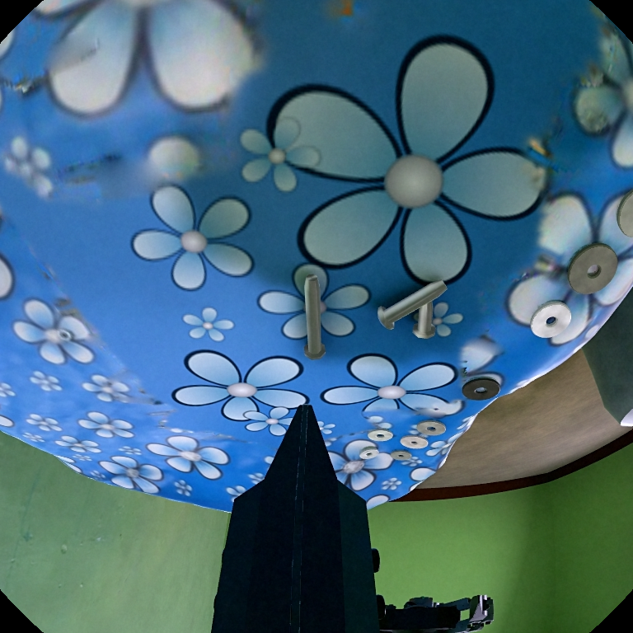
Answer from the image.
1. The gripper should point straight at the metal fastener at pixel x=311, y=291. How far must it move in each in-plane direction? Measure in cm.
right 0.1 centimeters; up 2.8 centimeters
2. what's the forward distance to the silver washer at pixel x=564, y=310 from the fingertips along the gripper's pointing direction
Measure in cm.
0.6 centimeters
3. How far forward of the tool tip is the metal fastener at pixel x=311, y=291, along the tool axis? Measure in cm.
1.7 centimeters
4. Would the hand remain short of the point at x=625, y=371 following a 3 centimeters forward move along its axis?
yep
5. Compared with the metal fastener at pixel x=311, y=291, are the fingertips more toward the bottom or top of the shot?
bottom
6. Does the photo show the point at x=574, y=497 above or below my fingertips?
below
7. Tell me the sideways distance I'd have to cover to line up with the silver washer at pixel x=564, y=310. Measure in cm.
right 8.8 centimeters
